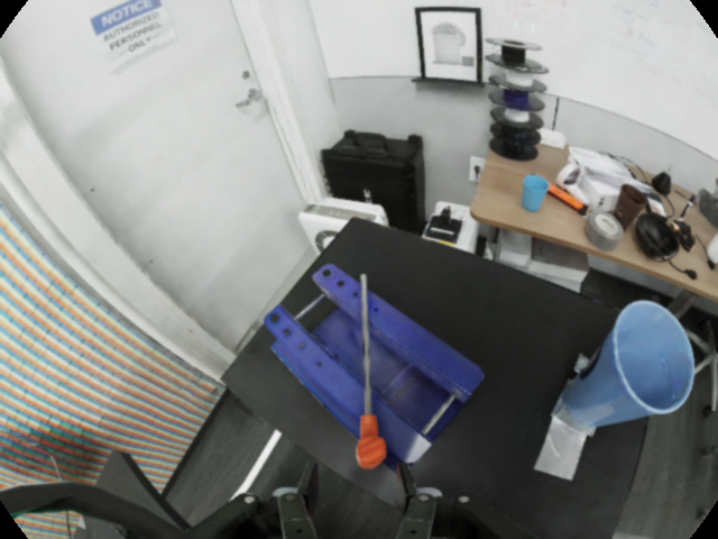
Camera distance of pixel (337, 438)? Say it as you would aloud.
Two hundred sixty-eight millimetres

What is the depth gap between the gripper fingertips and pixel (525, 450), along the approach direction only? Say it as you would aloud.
Seventy-seven millimetres

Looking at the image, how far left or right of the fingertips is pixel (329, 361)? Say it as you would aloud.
Left twenty-four millimetres

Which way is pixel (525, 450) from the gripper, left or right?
Right

